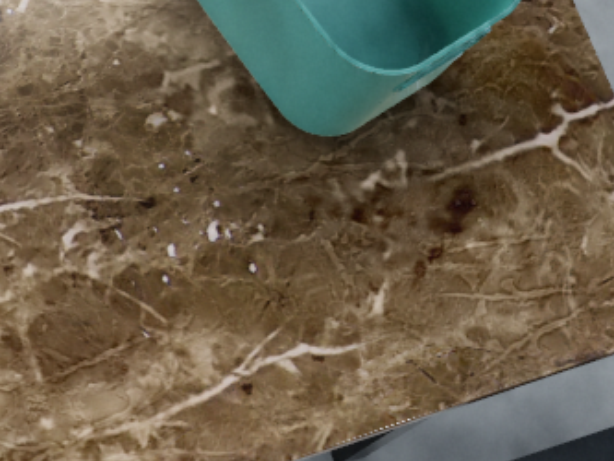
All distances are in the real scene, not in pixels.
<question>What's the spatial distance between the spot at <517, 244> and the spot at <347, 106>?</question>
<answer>Around 18.4 cm, point to point.</answer>
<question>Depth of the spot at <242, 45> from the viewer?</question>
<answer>It's about 108.5 cm away.</answer>
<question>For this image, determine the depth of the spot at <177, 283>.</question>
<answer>About 105.0 cm.</answer>
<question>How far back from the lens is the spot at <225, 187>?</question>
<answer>Looks like 108.2 cm.</answer>
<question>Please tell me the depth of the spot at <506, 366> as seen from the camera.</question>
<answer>It's about 109.3 cm away.</answer>
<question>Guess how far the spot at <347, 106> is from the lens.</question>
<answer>It's about 103.8 cm away.</answer>
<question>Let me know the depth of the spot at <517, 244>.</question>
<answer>Estimated at 112.7 cm.</answer>
